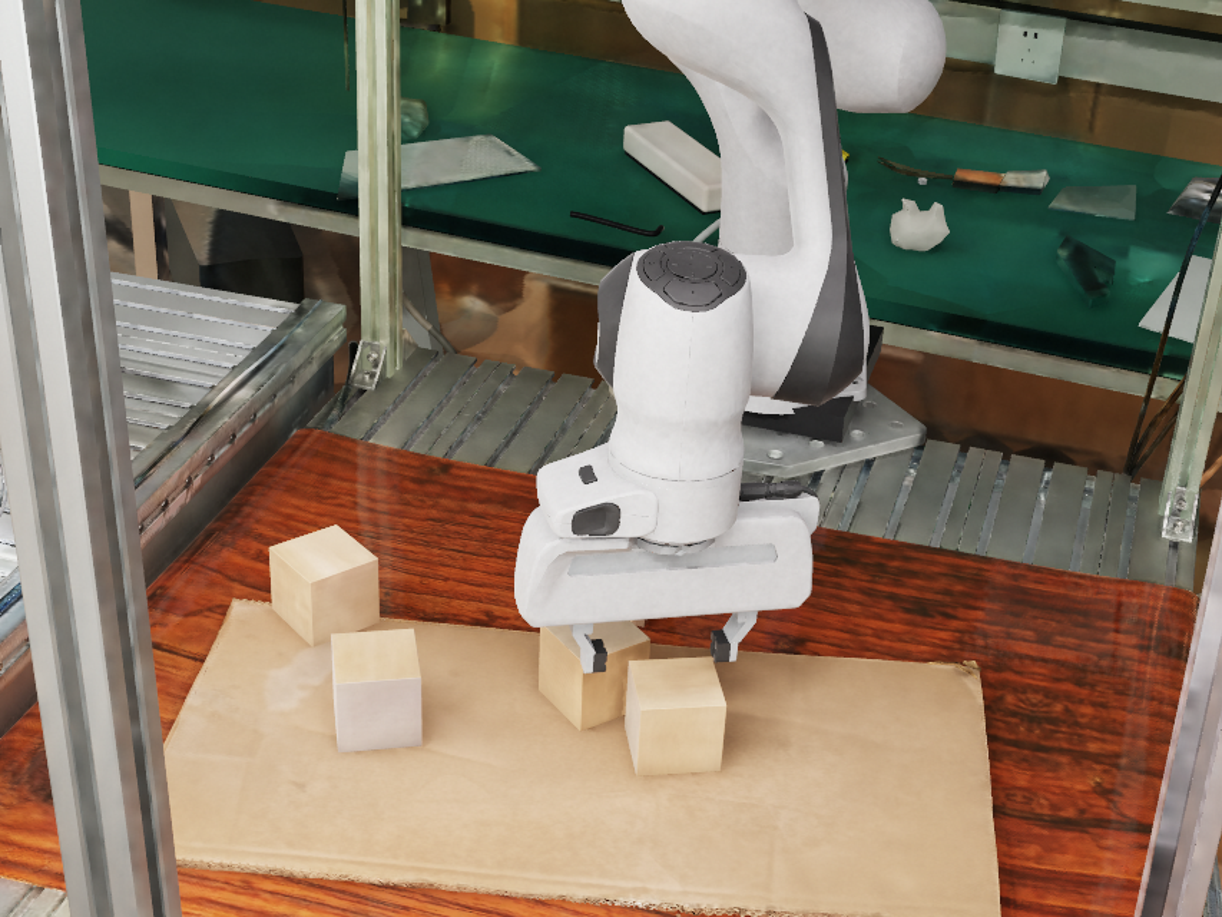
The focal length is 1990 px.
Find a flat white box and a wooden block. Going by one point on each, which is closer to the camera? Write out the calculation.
Flat white box: pixel (668, 142), depth ≈ 243.6 cm
Wooden block: pixel (672, 731), depth ≈ 137.6 cm
Compare the depths: 137.6 < 243.6
Closer: wooden block
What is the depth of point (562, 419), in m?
1.858
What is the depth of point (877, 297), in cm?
217.2
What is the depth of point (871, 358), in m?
1.916
